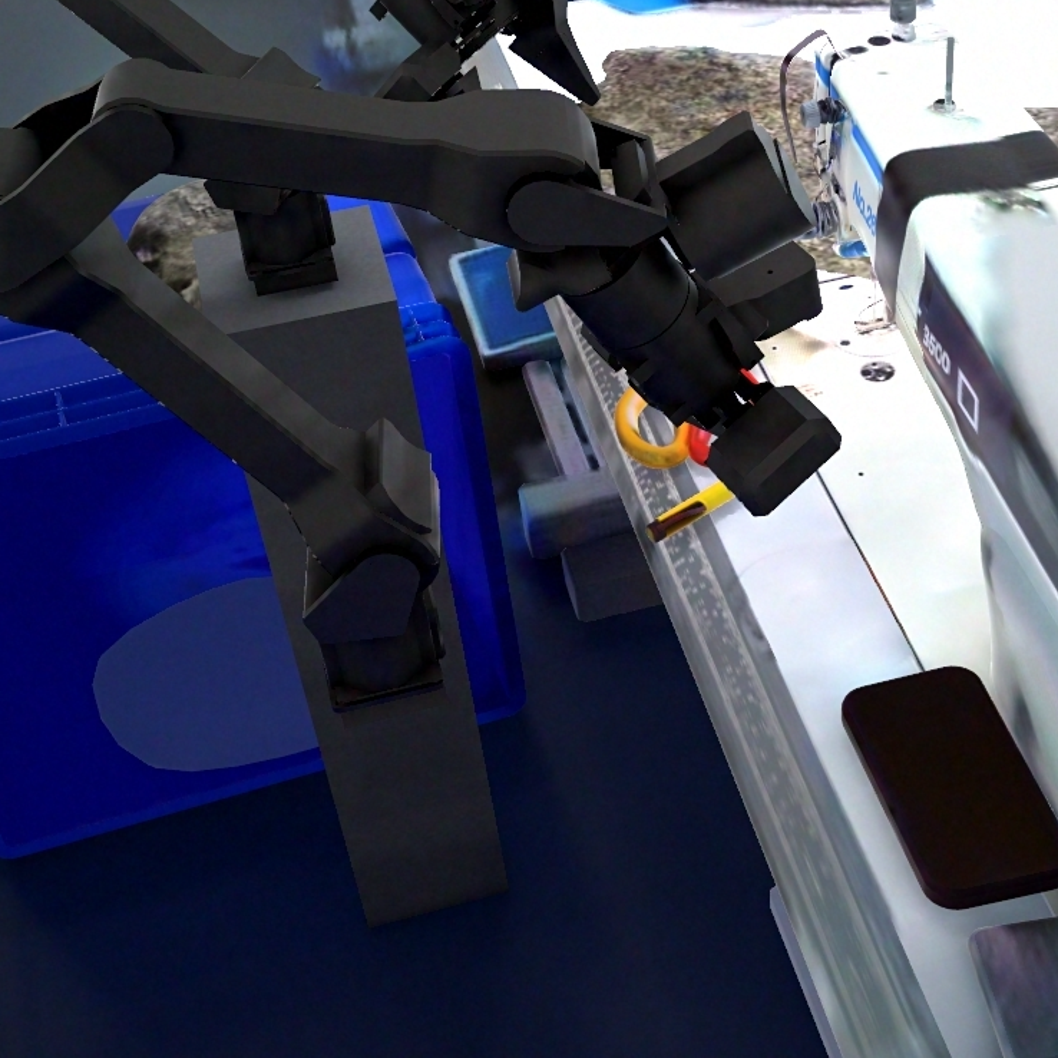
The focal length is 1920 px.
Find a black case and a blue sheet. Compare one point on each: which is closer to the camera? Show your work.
Black case: pixel (978, 853), depth ~ 100.0 cm
Blue sheet: pixel (644, 2), depth ~ 176.9 cm
Compare the depths: 100.0 < 176.9
Answer: black case
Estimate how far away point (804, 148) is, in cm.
156.1
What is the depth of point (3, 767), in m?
2.021
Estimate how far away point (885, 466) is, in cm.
126.1
